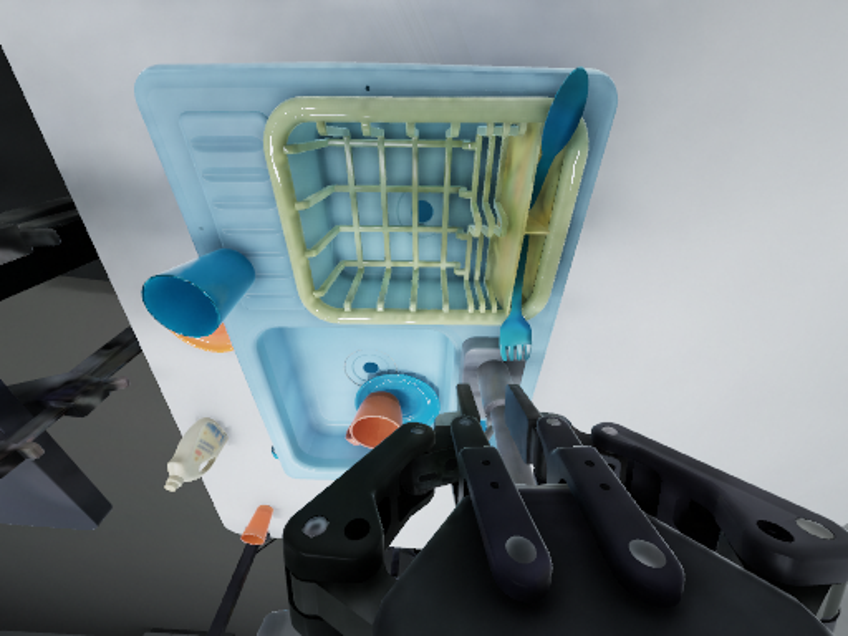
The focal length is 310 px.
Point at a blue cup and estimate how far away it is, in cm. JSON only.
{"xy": [194, 298], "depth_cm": 20.3}
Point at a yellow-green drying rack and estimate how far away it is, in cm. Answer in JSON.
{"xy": [525, 115], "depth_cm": 16.3}
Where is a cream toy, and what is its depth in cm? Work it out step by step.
Location: (192, 444)
Edge pixels: (177, 445), (210, 467)
Apparent span = √((210 − 177)² + (467 − 445)²) = 40 px
True span ≈ 5.8 cm
Depth = focal length × true span ÷ apparent span = 310 × 5.8 ÷ 40 = 45.0 cm
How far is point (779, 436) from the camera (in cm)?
46.3
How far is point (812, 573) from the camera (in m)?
0.07
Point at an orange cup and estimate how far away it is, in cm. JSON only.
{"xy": [259, 527], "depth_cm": 56.4}
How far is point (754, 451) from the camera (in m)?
0.48
